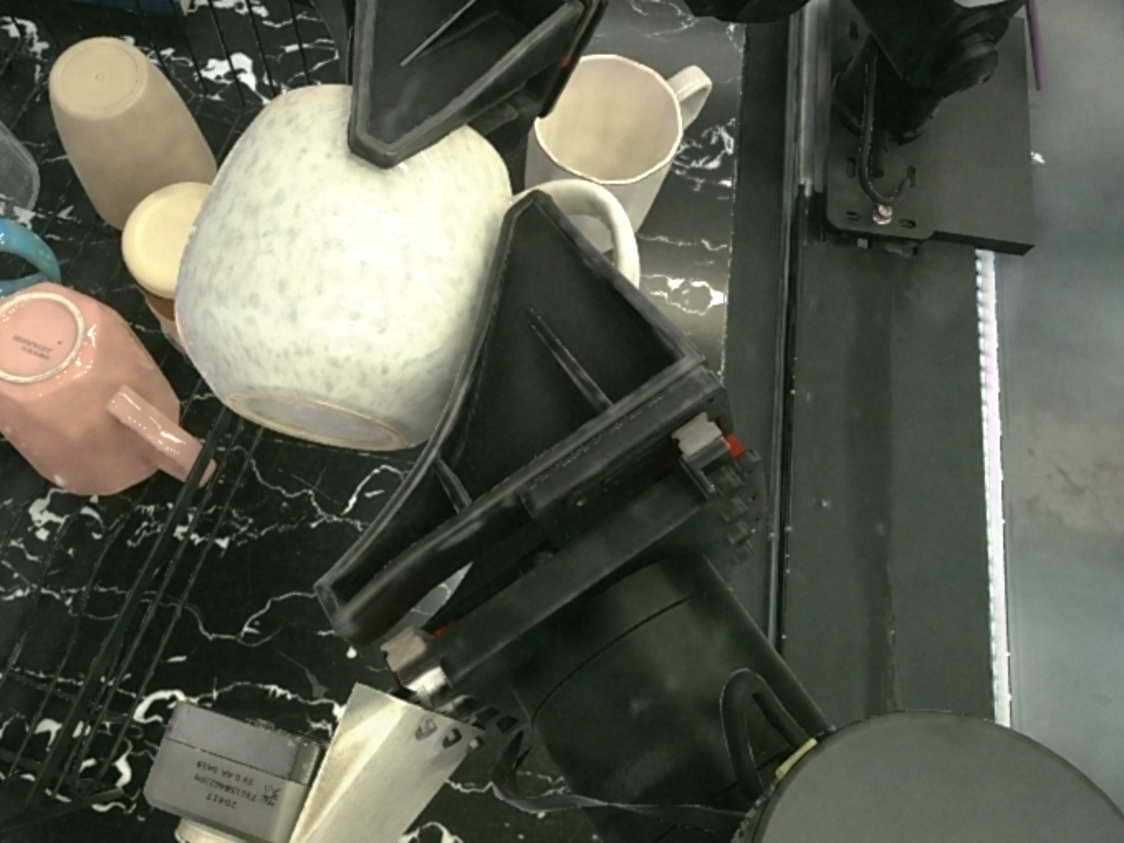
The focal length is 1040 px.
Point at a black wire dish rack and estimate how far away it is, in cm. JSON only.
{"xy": [209, 449], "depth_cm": 45.6}
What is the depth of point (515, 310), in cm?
26.7
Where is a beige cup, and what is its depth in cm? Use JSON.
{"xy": [101, 105], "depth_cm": 54.0}
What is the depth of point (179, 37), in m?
0.71
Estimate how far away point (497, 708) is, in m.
0.26
